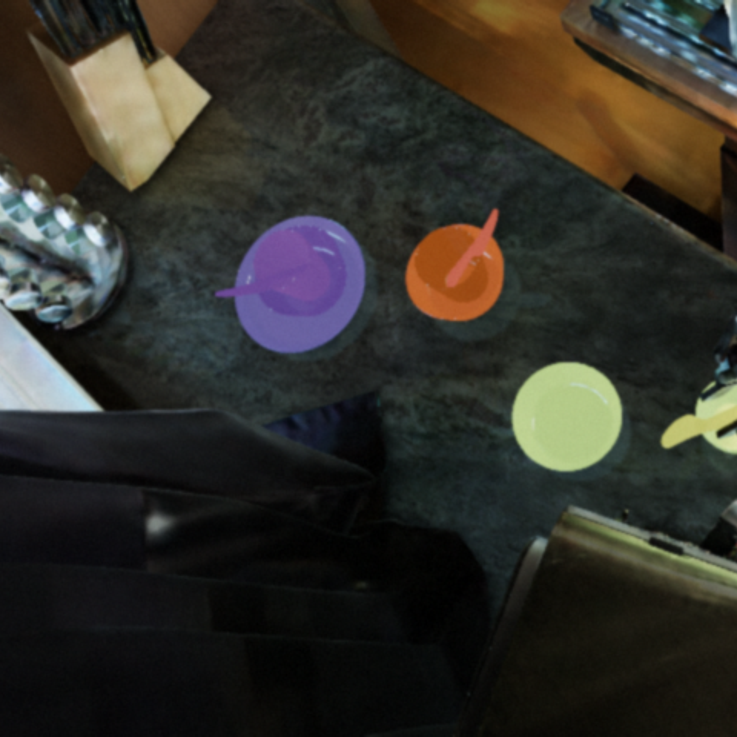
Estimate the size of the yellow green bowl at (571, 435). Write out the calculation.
Physical span ≈ 12.0 cm
Edges: (567, 362), (567, 471)
Apparent span = 471 − 362 = 109 px
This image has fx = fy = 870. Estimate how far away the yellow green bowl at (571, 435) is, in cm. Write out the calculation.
Distance from the camera = focal length × physical span / apparent span = 870 × 12.0 / 109 = 95.8 cm
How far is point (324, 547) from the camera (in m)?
0.929
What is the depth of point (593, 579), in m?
0.603
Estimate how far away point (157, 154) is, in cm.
124.9
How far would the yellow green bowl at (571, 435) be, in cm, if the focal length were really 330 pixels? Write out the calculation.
Distance from the camera = focal length × physical span / apparent span = 330 × 12.0 / 109 = 36.3 cm
